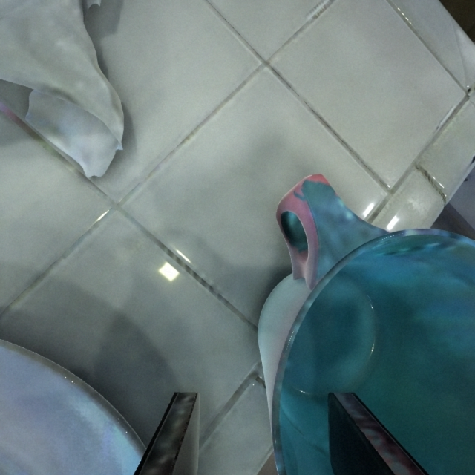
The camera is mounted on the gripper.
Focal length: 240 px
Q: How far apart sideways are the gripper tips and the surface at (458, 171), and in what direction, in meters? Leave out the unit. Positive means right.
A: +0.133
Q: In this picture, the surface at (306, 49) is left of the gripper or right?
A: right
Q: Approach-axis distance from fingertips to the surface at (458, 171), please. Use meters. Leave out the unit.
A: 0.073
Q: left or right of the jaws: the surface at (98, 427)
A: left
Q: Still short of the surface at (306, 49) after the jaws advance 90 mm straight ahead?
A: No.
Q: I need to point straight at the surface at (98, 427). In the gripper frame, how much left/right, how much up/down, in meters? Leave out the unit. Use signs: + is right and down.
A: -0.059, +0.011
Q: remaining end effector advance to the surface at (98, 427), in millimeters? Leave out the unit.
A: 17
